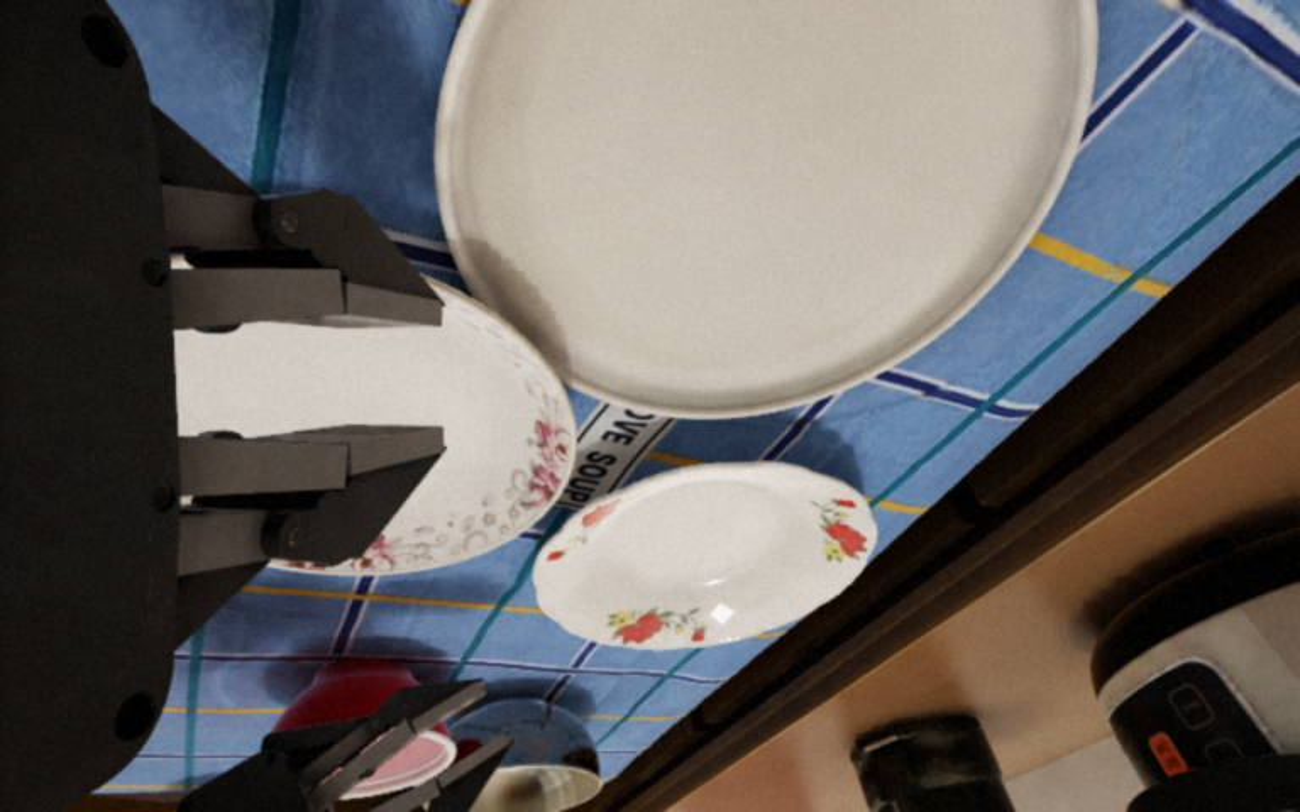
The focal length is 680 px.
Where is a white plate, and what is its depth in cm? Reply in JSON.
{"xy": [657, 584], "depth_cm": 40.5}
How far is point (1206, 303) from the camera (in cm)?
32.3
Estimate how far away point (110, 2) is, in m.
0.167
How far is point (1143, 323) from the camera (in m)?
0.347
